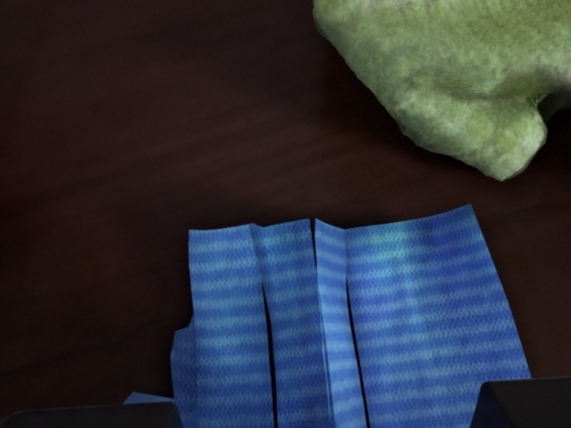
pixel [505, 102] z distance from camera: 17.1 cm
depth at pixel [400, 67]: 15.4 cm
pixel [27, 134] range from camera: 21.5 cm
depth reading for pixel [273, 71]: 22.0 cm
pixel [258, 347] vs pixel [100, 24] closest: Pixel [258, 347]
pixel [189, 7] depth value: 23.7 cm
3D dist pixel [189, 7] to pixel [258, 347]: 17.6 cm
